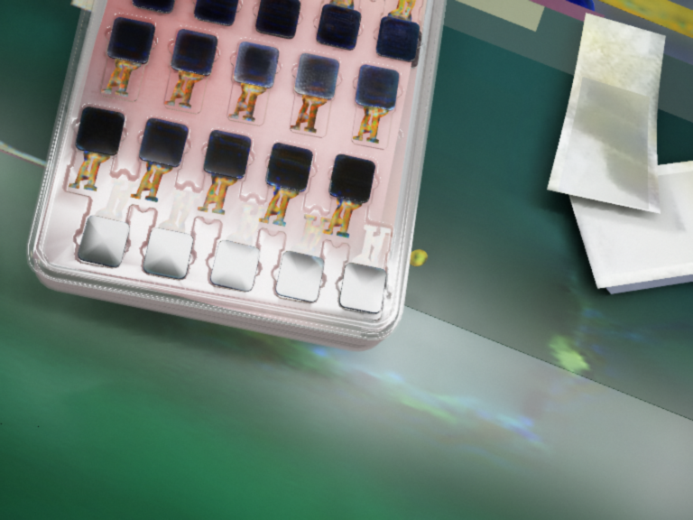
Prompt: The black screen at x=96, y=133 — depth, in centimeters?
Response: 102 centimetres

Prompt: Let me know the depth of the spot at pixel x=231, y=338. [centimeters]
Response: 106 centimetres

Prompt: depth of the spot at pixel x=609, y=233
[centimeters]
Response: 112 centimetres

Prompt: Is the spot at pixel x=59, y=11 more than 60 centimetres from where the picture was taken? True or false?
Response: true

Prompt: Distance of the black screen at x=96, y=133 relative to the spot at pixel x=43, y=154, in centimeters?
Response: 9 centimetres

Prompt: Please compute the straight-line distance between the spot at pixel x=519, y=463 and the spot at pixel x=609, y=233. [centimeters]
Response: 22 centimetres

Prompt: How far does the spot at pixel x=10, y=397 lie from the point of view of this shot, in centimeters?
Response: 102 centimetres

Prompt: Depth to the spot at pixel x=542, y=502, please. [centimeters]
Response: 106 centimetres

